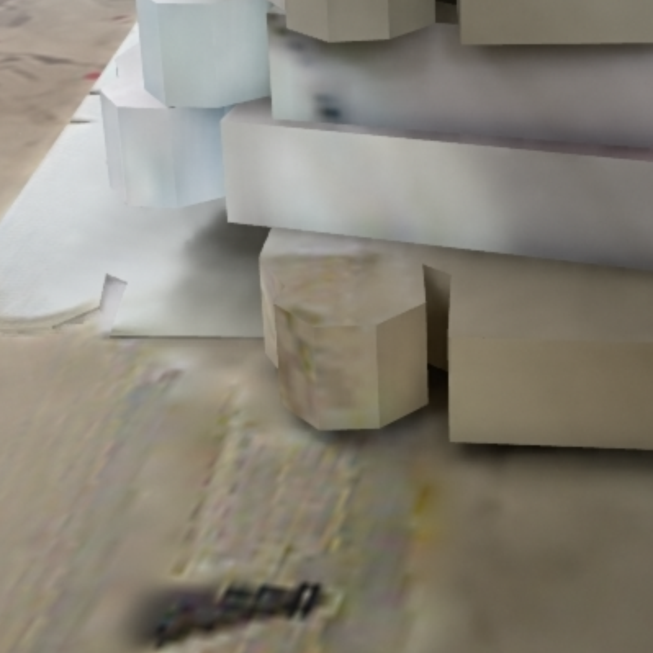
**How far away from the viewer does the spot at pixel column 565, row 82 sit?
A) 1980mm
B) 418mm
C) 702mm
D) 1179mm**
B

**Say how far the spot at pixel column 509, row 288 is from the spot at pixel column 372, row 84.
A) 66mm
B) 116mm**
A

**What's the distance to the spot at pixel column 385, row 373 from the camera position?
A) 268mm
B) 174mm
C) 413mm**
C

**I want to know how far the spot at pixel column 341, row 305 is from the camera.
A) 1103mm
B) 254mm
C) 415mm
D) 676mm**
C

